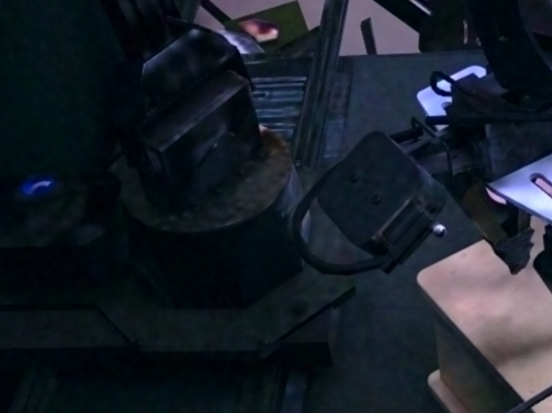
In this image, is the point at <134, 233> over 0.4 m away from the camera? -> yes
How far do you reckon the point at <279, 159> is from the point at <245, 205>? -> Approximately 0.051 m.
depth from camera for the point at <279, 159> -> Approximately 0.787 m.
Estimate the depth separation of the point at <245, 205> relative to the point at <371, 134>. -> I'd say 0.220 m.
